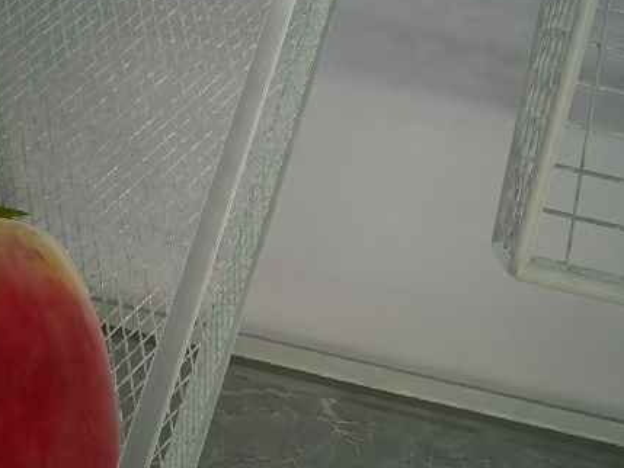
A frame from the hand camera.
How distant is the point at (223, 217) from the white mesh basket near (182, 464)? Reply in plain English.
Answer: I get 3.2 inches.
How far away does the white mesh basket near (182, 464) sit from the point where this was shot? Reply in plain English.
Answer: Estimated at 9.5 inches.
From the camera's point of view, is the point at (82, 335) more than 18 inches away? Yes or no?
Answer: No.
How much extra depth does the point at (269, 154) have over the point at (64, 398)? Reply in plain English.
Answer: That's about 1.4 inches.
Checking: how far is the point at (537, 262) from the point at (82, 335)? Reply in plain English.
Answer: Around 4.3 inches, point to point.
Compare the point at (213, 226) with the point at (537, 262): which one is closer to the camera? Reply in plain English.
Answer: The point at (213, 226), I think.
